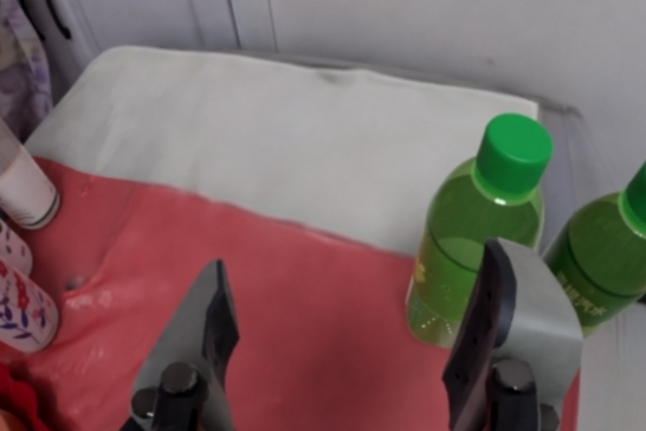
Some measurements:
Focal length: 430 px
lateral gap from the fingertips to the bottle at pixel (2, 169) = Left by 0.345 meters.
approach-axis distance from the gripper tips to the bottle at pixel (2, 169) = 0.180 meters.
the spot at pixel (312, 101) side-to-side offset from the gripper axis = Left by 0.054 meters.
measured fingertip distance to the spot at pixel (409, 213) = 0.275 meters.
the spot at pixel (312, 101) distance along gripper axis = 0.373 meters.
